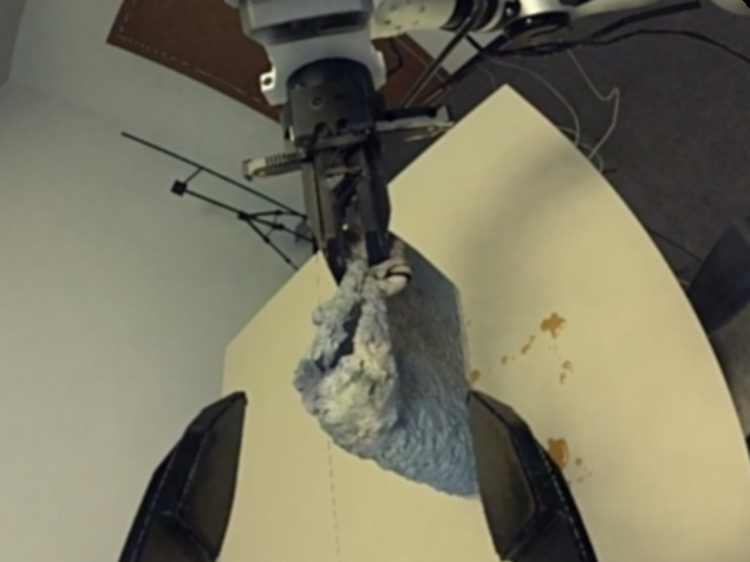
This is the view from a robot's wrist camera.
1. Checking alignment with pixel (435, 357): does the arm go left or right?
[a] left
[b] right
b
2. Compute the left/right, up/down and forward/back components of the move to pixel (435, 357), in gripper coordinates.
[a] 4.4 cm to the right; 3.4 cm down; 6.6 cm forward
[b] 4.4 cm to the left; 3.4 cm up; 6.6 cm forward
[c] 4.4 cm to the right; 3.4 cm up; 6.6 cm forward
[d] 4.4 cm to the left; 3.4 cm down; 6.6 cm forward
a
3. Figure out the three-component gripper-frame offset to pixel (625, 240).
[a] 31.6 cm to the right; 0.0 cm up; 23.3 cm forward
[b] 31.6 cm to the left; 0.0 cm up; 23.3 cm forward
a
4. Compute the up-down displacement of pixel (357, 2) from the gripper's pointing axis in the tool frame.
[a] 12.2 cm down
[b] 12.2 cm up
b
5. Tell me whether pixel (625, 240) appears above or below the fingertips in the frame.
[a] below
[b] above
b
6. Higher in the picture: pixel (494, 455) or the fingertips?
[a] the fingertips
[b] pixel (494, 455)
a
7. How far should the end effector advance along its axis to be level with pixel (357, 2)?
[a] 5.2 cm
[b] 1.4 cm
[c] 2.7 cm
c
